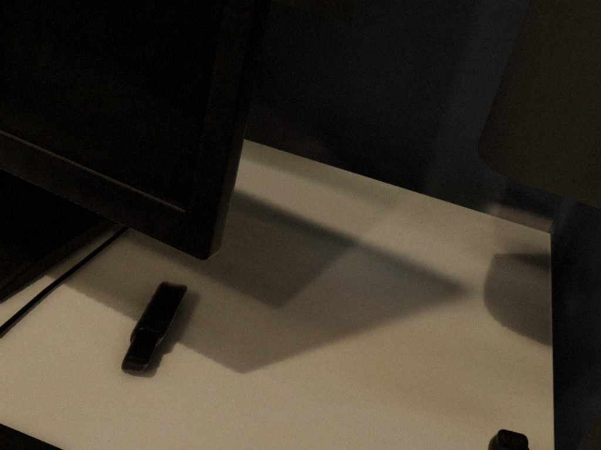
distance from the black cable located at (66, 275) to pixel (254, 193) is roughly 184 mm
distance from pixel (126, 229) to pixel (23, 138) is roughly 141 mm
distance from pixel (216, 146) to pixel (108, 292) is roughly 170 mm
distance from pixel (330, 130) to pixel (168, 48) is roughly 349 mm
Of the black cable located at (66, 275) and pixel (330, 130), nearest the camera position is the black cable located at (66, 275).
